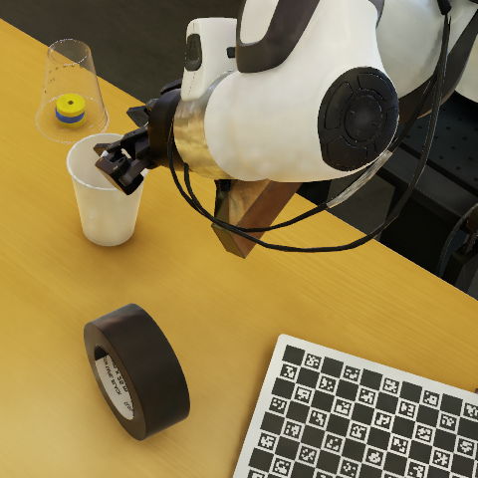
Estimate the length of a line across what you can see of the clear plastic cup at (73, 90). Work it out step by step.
True size ≈ 7.5 cm
Edges: (41, 100), (98, 83)
Apparent size = √((98 − 41)² + (100 − 83)²) = 59 px
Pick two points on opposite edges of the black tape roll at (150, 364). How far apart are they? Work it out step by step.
True size ≈ 11.9 cm
Edges: (108, 313), (166, 429)
Apparent size = √((166 − 108)² + (429 − 313)²) = 130 px
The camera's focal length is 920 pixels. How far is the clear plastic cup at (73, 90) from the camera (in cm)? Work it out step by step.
Depth = focal length × true size / apparent size = 920 × 7.5 / 59 = 116.9 cm
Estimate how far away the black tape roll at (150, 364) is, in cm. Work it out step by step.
Depth = focal length × true size / apparent size = 920 × 11.9 / 130 = 84.2 cm
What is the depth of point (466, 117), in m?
1.184
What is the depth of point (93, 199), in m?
0.987
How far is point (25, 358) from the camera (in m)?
0.952
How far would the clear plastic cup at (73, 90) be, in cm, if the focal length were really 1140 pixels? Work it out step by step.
Depth = focal length × true size / apparent size = 1140 × 7.5 / 59 = 144.9 cm
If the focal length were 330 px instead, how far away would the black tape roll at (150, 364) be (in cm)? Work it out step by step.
Depth = focal length × true size / apparent size = 330 × 11.9 / 130 = 30.2 cm
